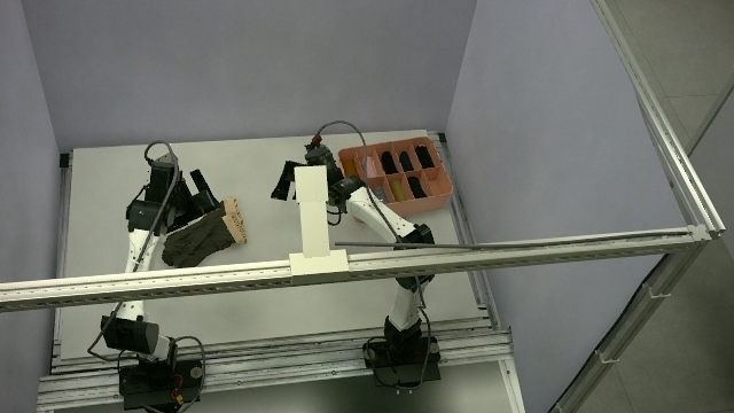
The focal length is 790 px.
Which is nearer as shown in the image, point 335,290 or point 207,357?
point 207,357

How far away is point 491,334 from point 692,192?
3.079ft

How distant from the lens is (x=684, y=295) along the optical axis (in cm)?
323.4

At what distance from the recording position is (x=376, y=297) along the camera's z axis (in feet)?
7.181

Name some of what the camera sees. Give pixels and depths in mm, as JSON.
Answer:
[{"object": "dark grey underwear", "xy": [221, 224], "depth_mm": 2245}]

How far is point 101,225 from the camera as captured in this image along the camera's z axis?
2238mm

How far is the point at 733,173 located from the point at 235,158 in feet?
5.583

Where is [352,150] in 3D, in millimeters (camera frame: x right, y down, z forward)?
(-44, -169, 2416)

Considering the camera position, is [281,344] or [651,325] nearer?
[281,344]

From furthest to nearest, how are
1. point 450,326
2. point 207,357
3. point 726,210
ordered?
1. point 726,210
2. point 450,326
3. point 207,357

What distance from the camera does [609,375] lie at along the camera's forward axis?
2975 millimetres

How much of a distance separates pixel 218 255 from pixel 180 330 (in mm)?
252

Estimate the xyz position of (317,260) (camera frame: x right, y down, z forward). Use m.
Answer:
(-0.071, 0.078, 1.137)

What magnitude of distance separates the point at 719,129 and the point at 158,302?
6.567 ft

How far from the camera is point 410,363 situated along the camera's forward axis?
2059mm

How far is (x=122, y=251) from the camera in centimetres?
219.3

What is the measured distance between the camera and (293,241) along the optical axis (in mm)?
2273

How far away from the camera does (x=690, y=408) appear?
2.927 metres
